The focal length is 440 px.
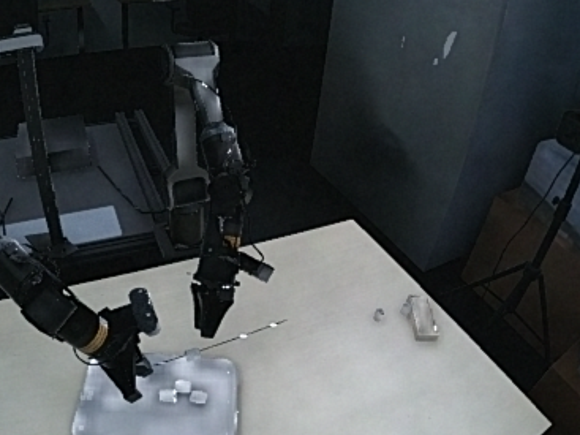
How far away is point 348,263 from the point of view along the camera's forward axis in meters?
1.00

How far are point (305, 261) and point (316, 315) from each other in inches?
6.31

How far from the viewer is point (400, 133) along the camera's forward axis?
2.09m

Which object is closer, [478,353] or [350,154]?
[478,353]

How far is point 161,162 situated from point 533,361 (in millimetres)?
1759

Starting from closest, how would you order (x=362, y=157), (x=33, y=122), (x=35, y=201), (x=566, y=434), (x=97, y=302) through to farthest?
(x=33, y=122) → (x=97, y=302) → (x=35, y=201) → (x=566, y=434) → (x=362, y=157)

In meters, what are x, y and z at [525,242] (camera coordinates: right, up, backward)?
(1.039, -0.122, -1.754)

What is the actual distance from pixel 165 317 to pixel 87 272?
48.8cm

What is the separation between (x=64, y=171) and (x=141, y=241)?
414 millimetres

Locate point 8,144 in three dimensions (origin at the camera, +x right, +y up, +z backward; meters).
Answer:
(-0.962, 0.239, -1.278)

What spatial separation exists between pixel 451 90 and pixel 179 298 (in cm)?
145.9

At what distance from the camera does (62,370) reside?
26.17 inches

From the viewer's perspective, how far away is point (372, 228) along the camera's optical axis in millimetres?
2412

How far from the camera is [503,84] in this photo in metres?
1.63

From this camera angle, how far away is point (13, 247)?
1.494ft

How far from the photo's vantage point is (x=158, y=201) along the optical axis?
1.09 meters

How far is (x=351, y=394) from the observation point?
28.34 inches

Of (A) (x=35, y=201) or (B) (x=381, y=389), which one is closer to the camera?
(B) (x=381, y=389)

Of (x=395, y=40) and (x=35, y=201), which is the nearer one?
(x=35, y=201)

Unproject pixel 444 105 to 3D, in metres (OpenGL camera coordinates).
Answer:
(0.682, 0.481, -1.801)

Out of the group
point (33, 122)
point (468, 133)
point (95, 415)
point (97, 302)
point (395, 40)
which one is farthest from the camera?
point (395, 40)

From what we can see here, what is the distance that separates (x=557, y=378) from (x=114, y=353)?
1439mm

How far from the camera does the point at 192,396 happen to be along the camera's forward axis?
650mm
